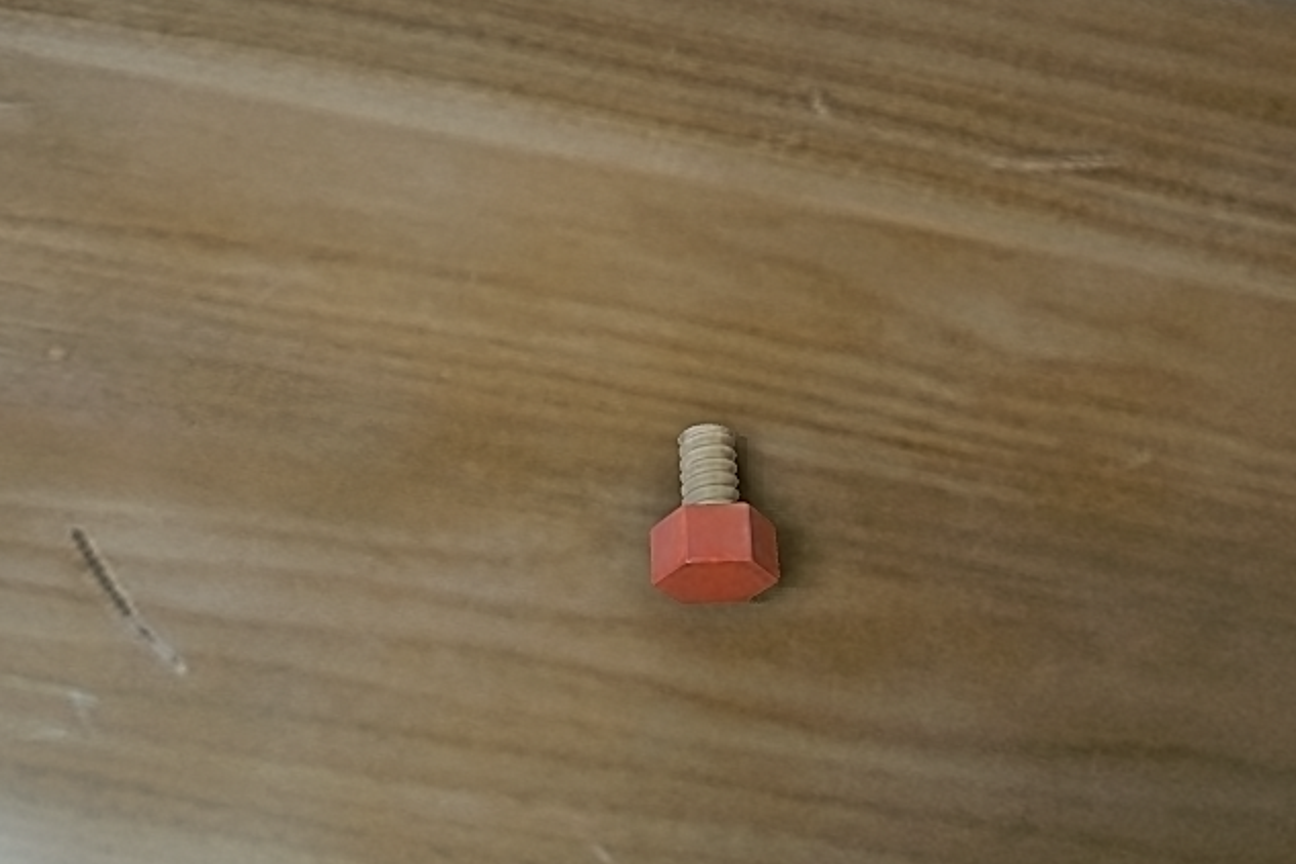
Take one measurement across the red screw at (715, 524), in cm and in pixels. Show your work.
Actual size ≈ 3.6 cm
Edge pixels: (715, 424), (715, 603)
Size in the image = 603 − 424 = 179 px
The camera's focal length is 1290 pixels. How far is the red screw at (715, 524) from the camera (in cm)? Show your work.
Distance from the camera = focal length × actual size ÷ size in the image = 1290 × 3.6 ÷ 179 = 25.9 cm
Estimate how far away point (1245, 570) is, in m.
0.273
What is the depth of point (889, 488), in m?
0.275
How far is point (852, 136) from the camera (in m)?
0.303
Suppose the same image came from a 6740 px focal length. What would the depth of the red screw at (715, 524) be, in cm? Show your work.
Distance from the camera = focal length × actual size ÷ size in the image = 6740 × 3.6 ÷ 179 = 135.6 cm
